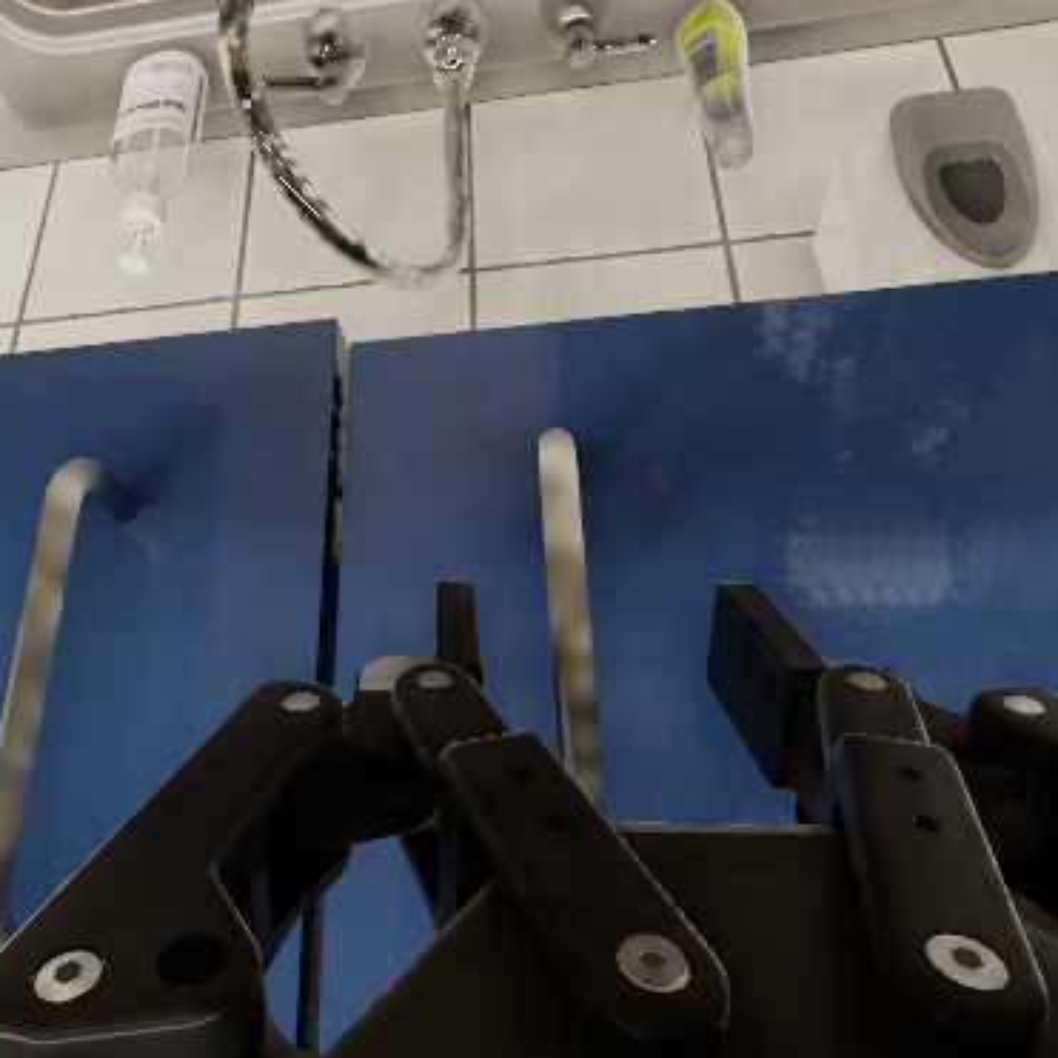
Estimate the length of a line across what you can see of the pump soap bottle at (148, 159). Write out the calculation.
True size ≈ 6.9 cm
Edge pixels: (111, 153), (196, 168)
Apparent size = √((196 - 111)² + (168 - 153)²) = 86 px
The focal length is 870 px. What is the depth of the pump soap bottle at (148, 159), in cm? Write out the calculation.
Depth = focal length × true size / apparent size = 870 × 6.9 / 86 = 69.8 cm
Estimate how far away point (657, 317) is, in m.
0.221
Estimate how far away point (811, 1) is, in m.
0.717
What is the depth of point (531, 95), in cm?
79.5
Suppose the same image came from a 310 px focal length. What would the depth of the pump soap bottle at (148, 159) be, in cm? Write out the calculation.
Depth = focal length × true size / apparent size = 310 × 6.9 / 86 = 24.9 cm
